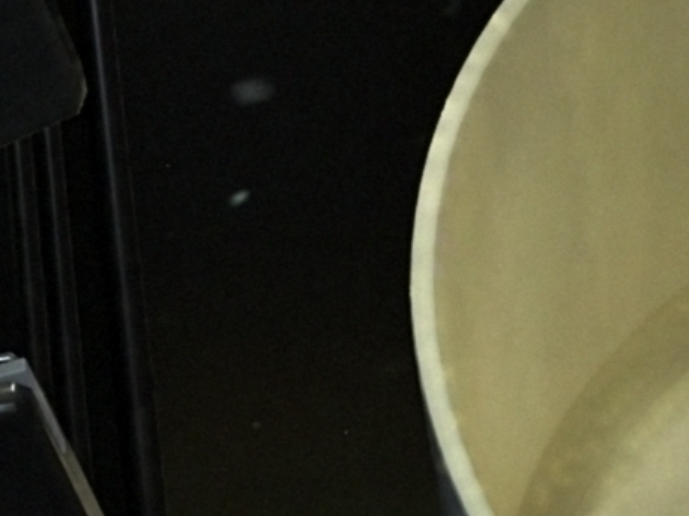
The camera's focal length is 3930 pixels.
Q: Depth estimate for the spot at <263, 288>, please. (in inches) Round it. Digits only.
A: 28
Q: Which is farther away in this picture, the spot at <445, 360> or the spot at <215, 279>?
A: spot at <215, 279>
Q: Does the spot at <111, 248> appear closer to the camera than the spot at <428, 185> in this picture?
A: No.
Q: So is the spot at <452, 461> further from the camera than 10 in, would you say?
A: Yes.
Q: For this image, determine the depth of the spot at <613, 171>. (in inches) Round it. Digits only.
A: 24
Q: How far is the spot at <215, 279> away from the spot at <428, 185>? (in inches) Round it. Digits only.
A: 6
